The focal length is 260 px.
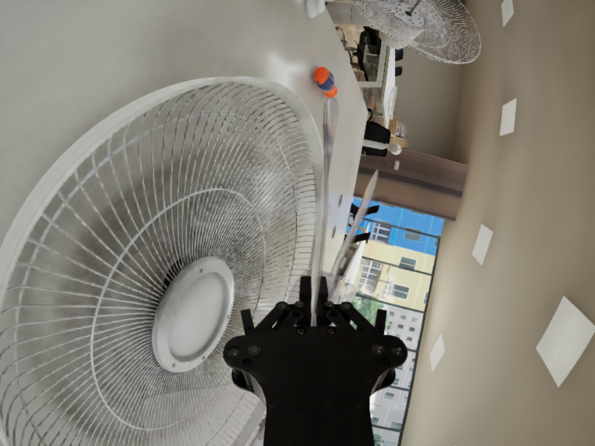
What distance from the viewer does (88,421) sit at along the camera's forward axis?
0.389 feet

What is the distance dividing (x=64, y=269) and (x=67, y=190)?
0.048m

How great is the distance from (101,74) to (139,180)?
0.258 ft

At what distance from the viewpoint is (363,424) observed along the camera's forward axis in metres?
0.079

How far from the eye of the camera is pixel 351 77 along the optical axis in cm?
70.2

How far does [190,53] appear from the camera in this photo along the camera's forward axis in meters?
0.161

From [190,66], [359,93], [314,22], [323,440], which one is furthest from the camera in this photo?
[359,93]

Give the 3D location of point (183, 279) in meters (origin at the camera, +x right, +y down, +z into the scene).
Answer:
(-0.100, 0.050, 0.211)

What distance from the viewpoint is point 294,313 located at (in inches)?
5.64

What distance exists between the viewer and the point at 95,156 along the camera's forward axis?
0.391 ft

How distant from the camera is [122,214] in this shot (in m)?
0.149

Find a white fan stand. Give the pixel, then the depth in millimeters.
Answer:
(410,24), 523 millimeters

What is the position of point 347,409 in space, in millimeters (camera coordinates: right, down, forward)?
(20, 76, 86)

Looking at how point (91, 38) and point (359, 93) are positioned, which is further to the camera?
point (359, 93)

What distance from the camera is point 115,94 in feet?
0.388

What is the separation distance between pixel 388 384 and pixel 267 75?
0.321 m

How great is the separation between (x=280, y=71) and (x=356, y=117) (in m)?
0.712

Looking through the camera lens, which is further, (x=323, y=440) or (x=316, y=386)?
(x=316, y=386)
